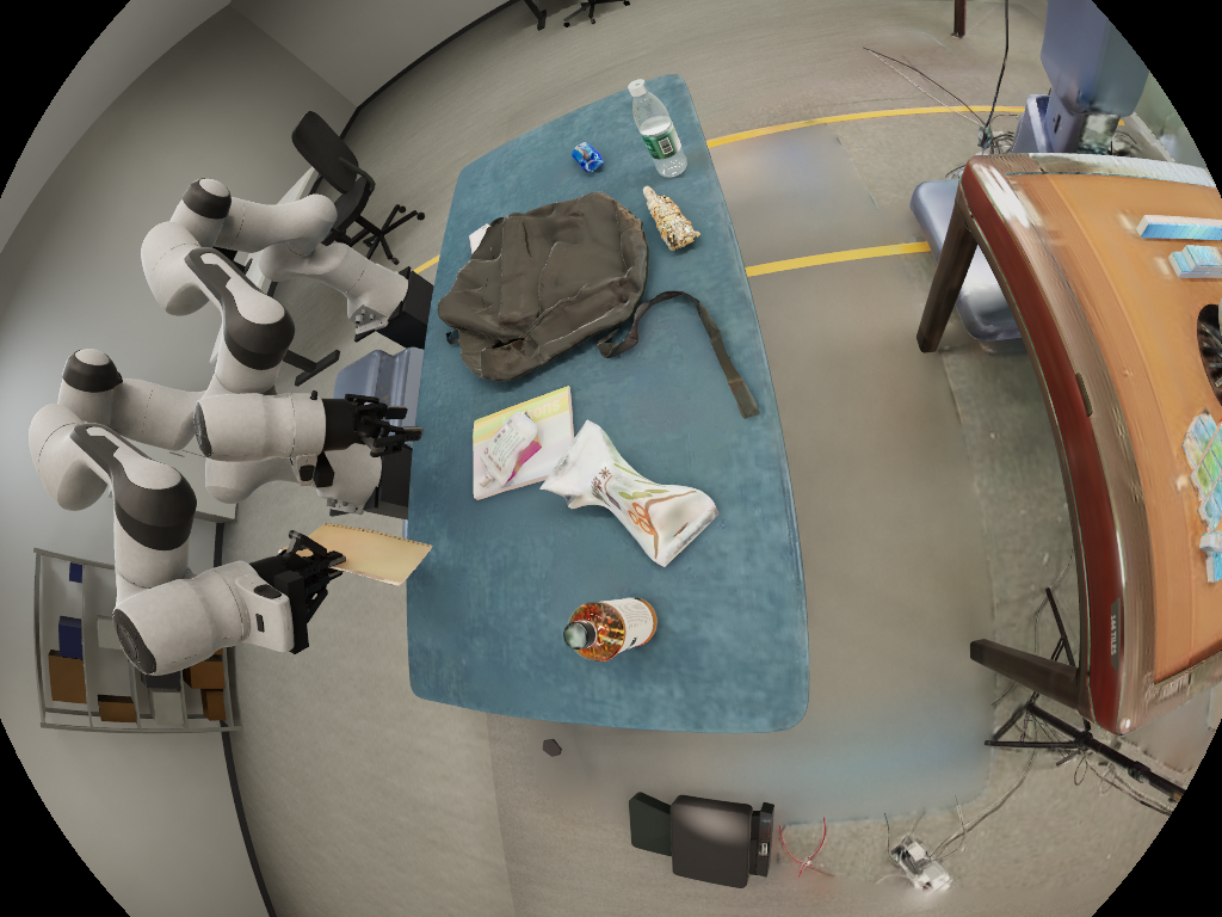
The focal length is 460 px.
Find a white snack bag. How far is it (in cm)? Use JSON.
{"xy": [598, 481], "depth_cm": 60.9}
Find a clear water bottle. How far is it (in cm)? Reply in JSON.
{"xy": [660, 136], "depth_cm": 68.5}
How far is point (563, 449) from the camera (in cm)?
72.4
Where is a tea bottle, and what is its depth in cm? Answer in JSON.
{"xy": [624, 620], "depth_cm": 49.2}
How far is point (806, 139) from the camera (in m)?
1.522
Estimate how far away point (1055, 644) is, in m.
0.786
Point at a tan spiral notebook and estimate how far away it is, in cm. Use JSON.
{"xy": [356, 542], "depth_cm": 64.0}
